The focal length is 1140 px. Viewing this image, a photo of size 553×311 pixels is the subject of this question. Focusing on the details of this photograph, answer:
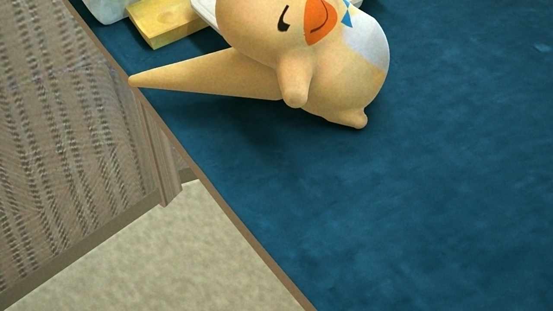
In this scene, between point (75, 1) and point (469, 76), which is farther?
point (75, 1)

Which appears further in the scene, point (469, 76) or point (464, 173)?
point (469, 76)

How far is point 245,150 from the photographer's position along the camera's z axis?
41.14 inches

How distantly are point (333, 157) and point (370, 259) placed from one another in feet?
0.433

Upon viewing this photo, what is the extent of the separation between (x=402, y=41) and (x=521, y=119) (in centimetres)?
16.7

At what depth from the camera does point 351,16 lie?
1022 mm

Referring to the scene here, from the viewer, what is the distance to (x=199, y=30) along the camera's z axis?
1.201 meters

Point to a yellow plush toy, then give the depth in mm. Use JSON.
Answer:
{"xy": [289, 38], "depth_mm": 992}

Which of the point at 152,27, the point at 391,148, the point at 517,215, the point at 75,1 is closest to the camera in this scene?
the point at 517,215

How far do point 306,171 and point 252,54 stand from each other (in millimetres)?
114

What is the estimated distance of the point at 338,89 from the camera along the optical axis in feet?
3.323

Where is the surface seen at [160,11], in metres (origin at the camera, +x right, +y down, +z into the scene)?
(-0.122, -0.153, 1.208)

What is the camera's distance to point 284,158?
40.56 inches

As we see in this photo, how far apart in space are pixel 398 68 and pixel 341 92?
12.1 cm

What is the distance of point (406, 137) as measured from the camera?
1035mm

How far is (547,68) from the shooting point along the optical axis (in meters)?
1.091

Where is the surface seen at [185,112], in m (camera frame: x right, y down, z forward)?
(-0.088, -0.041, 1.096)

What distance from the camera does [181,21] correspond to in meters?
1.189
